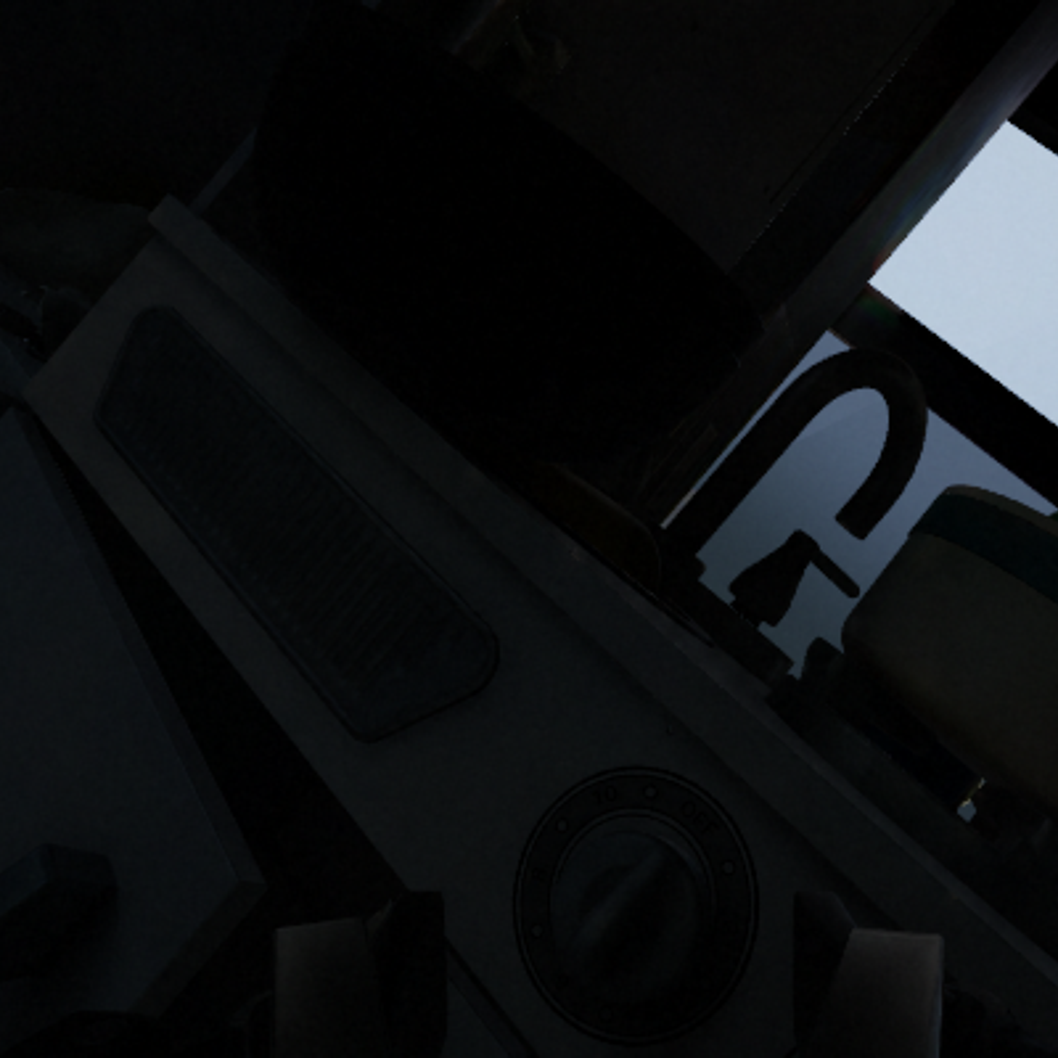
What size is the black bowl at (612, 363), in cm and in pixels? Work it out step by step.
Real span ≈ 14.1 cm
Edge pixels: (257, 133), (666, 431)
Apparent span = √((666 - 257)² + (431 - 133)²) = 506 px
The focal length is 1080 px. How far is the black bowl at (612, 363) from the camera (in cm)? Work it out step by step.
Depth = focal length · real span / apparent span = 1080 · 14.1 / 506 = 30.1 cm
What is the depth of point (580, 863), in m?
0.239
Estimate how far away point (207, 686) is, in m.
0.533
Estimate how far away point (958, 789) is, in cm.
45.5
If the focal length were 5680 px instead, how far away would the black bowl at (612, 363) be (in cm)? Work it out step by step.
Depth = focal length · real span / apparent span = 5680 · 14.1 / 506 = 158.3 cm
